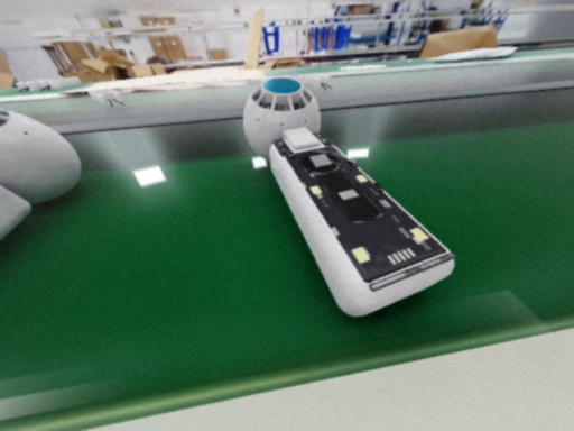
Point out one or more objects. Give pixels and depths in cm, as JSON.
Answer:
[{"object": "white handheld fan", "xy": [318, 184], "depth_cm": 8.5}, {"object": "beige sheet", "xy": [135, 86], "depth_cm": 49.0}, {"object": "white casing", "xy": [323, 81], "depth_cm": 42.8}]

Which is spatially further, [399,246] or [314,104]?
[314,104]

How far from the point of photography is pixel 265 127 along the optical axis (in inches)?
4.80

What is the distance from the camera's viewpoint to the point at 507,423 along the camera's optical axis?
4.3 cm

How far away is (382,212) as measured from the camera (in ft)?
0.237

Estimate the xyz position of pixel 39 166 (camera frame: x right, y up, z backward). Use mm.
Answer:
(-169, 33, -116)

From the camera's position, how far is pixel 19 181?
0.111 meters

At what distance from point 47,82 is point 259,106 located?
94.0 cm

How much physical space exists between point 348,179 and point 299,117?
0.209 ft

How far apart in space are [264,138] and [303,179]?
0.060 m

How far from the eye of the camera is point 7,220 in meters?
0.102

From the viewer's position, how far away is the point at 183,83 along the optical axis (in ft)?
1.620

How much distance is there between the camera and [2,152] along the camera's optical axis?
104 millimetres

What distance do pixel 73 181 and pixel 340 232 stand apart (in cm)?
21.1

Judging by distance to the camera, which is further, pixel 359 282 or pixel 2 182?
pixel 2 182

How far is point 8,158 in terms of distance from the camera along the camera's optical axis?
0.346ft

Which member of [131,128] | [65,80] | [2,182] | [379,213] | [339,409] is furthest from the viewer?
[65,80]

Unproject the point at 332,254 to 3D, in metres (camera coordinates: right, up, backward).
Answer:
(0.017, -0.014, -0.064)
